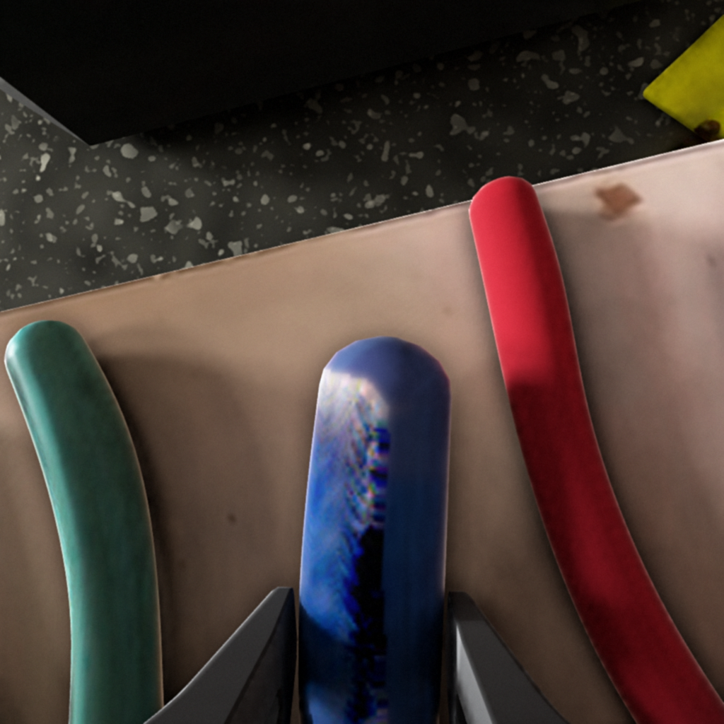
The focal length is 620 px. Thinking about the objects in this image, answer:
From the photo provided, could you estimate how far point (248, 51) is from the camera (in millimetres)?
429

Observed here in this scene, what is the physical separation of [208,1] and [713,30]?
38.4 centimetres

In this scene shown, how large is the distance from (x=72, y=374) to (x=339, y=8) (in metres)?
0.378

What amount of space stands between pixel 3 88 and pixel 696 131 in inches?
21.43

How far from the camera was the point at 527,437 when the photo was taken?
0.342 ft

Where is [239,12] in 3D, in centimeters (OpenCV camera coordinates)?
(-7.7, -22.0, 38.8)

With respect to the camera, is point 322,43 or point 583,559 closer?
point 583,559

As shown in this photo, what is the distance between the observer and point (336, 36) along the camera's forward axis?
433 millimetres

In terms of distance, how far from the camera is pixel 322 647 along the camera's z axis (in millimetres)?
89

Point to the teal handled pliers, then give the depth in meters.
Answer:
[83, 413], 0.108 meters

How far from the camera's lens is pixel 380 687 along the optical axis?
87mm

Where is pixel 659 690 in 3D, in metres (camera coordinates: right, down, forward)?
(0.046, 0.051, 0.096)

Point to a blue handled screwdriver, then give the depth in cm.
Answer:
(355, 658), 8.7 cm

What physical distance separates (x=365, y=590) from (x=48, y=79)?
44.6cm

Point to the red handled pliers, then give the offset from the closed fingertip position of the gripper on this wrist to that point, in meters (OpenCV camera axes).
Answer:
(645, 647), offset (0.043, 0.002, -0.007)

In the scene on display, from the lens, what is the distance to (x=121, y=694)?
10.3cm

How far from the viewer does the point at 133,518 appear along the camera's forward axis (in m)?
0.108

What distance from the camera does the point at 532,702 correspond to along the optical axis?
0.068m

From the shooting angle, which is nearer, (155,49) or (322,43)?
(155,49)
